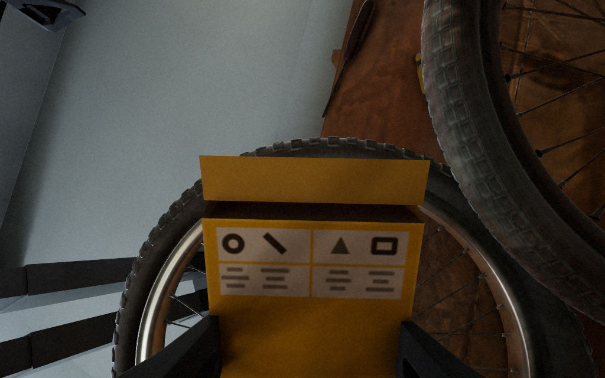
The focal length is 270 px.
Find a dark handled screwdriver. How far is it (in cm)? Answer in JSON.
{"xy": [367, 10], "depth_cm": 42.6}
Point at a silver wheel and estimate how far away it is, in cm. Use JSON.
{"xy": [521, 367], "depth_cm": 28.0}
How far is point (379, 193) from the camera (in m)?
0.083
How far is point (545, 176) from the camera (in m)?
0.203
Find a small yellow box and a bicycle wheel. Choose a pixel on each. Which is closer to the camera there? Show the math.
Small yellow box: pixel (307, 271), depth ≈ 8.8 cm
Bicycle wheel: pixel (546, 244), depth ≈ 19.2 cm
Comparison: 8.8 < 19.2
Closer: small yellow box
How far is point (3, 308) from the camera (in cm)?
38.9
